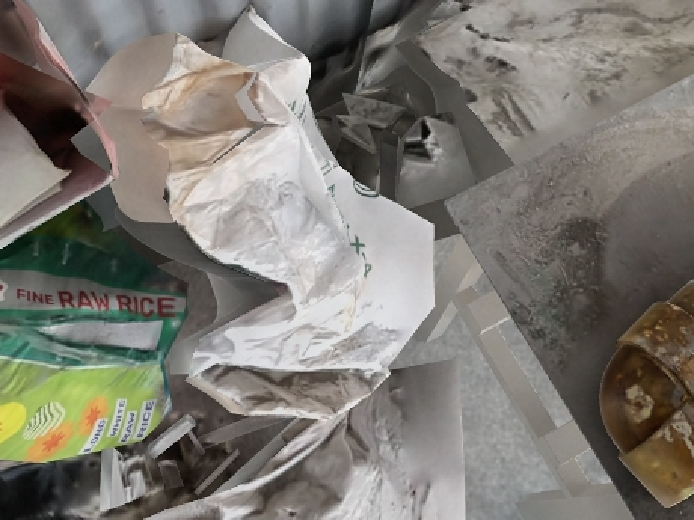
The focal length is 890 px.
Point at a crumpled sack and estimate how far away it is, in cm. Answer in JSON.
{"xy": [171, 159], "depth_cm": 94.8}
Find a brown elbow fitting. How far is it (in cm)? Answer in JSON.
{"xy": [663, 434], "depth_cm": 81.2}
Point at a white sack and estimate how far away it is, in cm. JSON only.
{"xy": [260, 44], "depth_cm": 112.4}
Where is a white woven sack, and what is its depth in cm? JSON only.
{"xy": [317, 333], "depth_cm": 109.1}
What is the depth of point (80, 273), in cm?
113.3
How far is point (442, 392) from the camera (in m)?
1.179
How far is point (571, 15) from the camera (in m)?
1.299
